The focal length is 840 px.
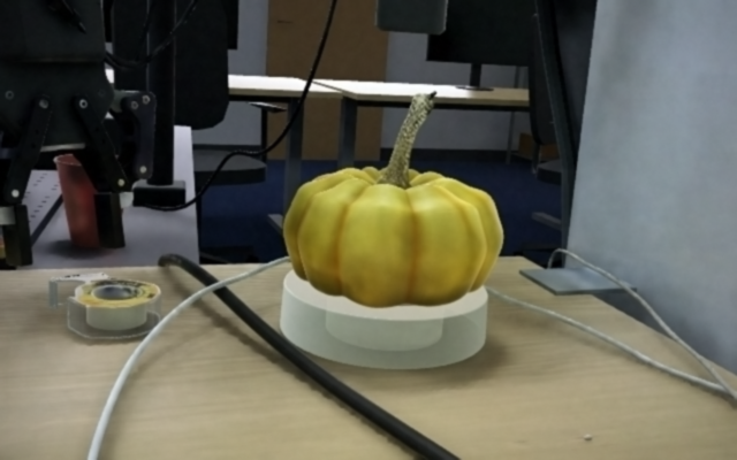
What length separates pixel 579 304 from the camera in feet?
2.017

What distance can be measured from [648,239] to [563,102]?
451mm

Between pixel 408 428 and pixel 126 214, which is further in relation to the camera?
pixel 126 214

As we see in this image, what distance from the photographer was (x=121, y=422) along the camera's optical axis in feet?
1.281

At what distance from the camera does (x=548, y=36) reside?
103.4 centimetres

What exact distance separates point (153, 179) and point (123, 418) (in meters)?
0.684

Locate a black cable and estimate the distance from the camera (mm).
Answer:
(432, 453), 368 mm

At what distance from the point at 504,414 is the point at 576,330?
151 mm

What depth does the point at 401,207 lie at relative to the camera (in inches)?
18.34

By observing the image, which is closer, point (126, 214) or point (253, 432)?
point (253, 432)

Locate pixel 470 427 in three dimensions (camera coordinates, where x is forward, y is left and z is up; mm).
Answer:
(410, -50, -97)

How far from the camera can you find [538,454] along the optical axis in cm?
38.8

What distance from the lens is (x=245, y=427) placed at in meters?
0.394

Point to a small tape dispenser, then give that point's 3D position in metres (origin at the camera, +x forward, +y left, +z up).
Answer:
[119,314], at (0.485, 0.144, -0.049)

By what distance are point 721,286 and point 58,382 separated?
421 millimetres

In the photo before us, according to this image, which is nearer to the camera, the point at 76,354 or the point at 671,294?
the point at 76,354

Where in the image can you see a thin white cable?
(670, 332)

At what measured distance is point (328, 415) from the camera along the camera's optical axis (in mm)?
412

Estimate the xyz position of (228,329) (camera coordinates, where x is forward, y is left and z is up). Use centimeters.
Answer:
(51.6, 8.6, -6.1)

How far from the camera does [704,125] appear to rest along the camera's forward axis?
0.578m
